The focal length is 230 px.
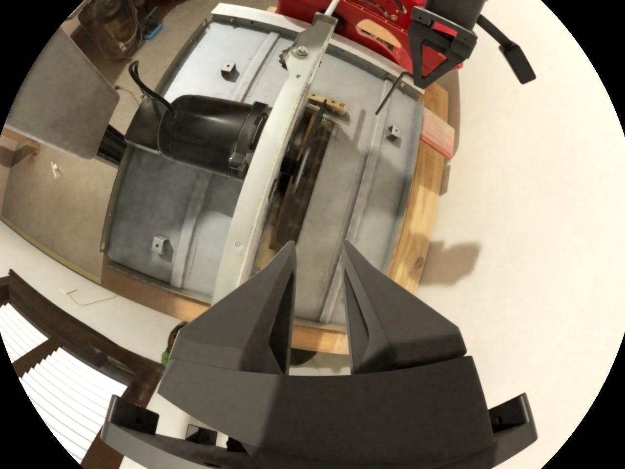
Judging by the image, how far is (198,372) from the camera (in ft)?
0.119

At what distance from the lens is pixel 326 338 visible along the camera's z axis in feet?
1.436

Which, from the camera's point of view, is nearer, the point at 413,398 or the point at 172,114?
the point at 413,398

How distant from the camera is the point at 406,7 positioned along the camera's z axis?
0.467 meters

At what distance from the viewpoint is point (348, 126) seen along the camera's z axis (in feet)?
1.385

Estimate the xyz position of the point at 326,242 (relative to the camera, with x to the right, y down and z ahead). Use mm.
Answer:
(27, 15, 424)

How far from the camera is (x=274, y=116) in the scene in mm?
170

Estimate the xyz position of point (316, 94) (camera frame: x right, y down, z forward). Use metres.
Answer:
(0.007, -0.270, 0.378)

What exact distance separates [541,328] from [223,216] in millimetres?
652

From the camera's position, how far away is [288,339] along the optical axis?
0.091 m

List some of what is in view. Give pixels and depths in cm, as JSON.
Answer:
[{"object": "thick black cable", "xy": [142, 86], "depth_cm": 19.2}]

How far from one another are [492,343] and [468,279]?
0.599 ft

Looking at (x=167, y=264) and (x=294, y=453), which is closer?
(x=294, y=453)

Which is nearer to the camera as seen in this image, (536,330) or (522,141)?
(536,330)

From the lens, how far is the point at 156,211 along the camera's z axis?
33.9 centimetres

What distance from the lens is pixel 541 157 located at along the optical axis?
31.5cm

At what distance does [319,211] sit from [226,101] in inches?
9.78

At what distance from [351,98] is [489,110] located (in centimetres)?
49.7
